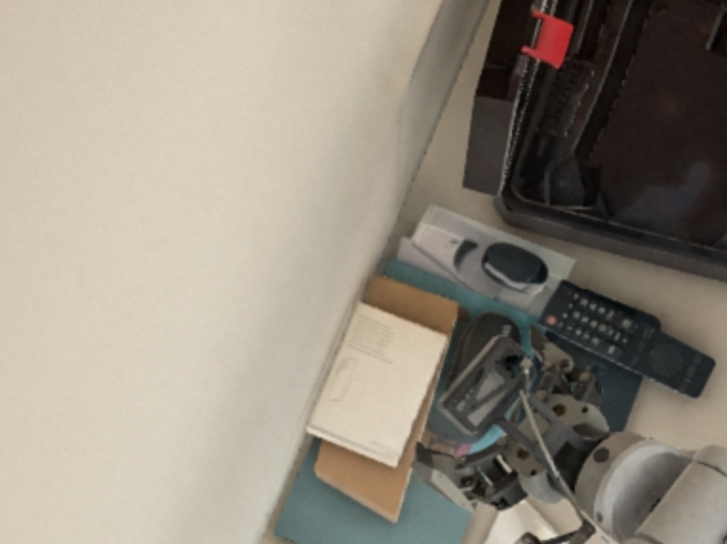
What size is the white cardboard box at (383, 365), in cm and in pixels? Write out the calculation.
Actual span ≈ 12.5 cm
Edges: (350, 448), (403, 318)
Span in pixels = sqrt((403 - 350)^2 + (448 - 318)^2) = 140 px
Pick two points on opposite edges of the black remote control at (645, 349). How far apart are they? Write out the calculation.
Actual span ≈ 16.1 cm
Edges: (548, 301), (707, 380)
Span in pixels = sqrt((707 - 548)^2 + (380 - 301)^2) = 178 px
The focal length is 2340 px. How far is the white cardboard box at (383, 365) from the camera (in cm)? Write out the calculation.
Distance from the camera = focal length * actual span / span in pixels = 2340 * 12.5 / 140 = 208.9 cm
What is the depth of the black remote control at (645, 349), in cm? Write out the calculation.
Distance from the camera = focal length * actual span / span in pixels = 2340 * 16.1 / 178 = 211.7 cm
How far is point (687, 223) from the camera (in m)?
2.121
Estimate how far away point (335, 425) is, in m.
2.025
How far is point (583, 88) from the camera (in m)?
2.136
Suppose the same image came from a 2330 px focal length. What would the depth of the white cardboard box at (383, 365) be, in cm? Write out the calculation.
Distance from the camera = focal length * actual span / span in pixels = 2330 * 12.5 / 140 = 208.0 cm
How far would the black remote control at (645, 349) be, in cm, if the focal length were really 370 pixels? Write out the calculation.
Distance from the camera = focal length * actual span / span in pixels = 370 * 16.1 / 178 = 33.5 cm
